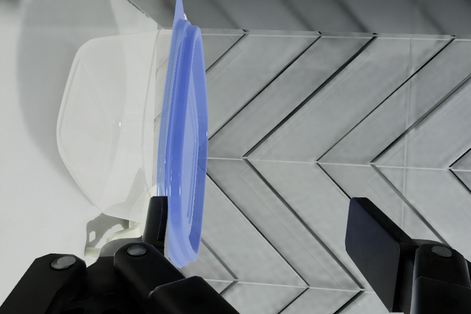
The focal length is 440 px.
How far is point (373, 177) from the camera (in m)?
0.519
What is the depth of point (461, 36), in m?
0.506
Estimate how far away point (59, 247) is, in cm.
25.6
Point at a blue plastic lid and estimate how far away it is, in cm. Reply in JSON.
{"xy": [175, 138], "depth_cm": 18.5}
